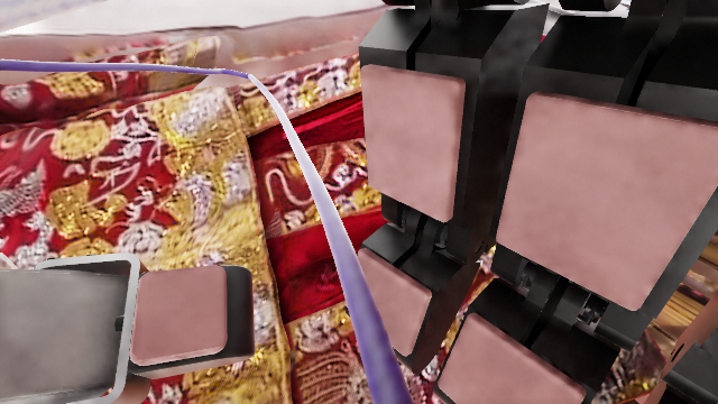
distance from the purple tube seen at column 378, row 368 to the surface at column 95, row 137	15.1 inches.
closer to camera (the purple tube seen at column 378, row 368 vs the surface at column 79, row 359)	The purple tube seen at column 378, row 368.
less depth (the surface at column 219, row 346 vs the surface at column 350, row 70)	The surface at column 219, row 346.
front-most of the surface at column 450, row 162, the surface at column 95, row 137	The surface at column 450, row 162.
